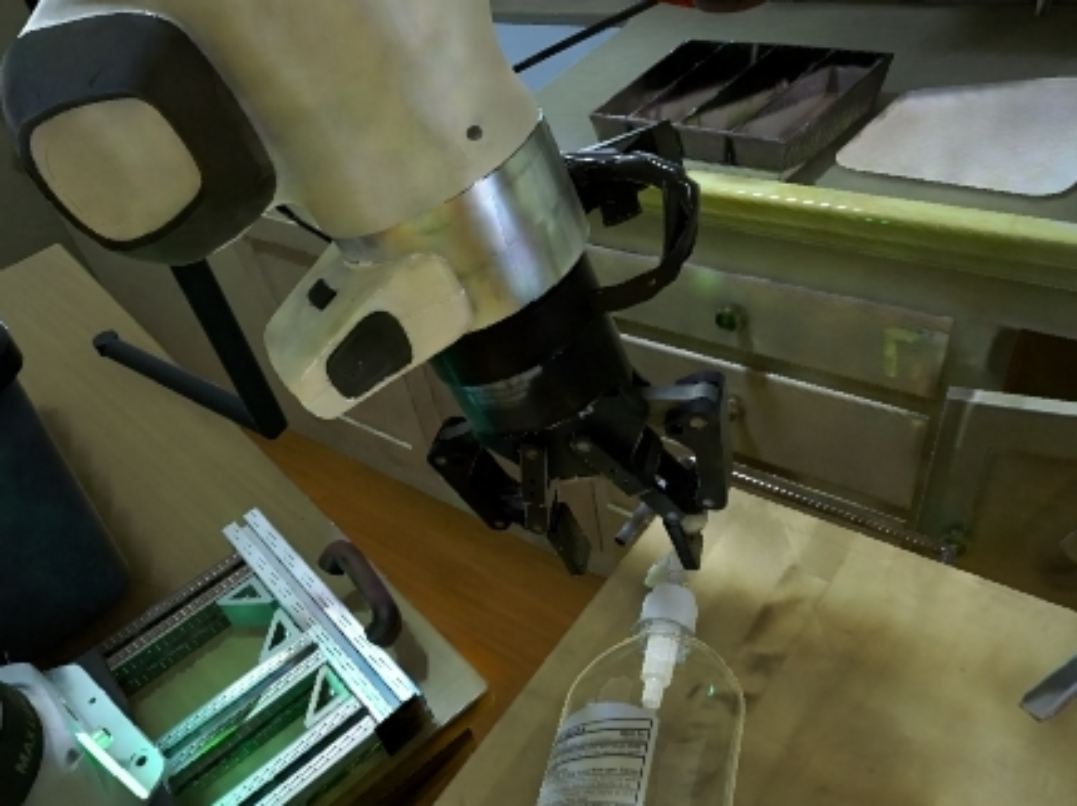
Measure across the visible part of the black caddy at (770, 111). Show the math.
Physical size ~ 27.8 cm
Edges: (607, 98), (858, 119)
Size in pixels = sqrt((858 - 607)**2 + (119 - 98)**2) = 252 px
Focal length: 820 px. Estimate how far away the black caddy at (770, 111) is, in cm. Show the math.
Depth = focal length * physical size / size in pixels = 820 * 27.8 / 252 = 90.5 cm
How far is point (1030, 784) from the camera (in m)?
0.389
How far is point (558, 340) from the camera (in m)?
0.302
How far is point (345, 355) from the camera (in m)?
0.277
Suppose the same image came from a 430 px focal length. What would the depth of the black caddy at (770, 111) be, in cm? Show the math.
Depth = focal length * physical size / size in pixels = 430 * 27.8 / 252 = 47.4 cm
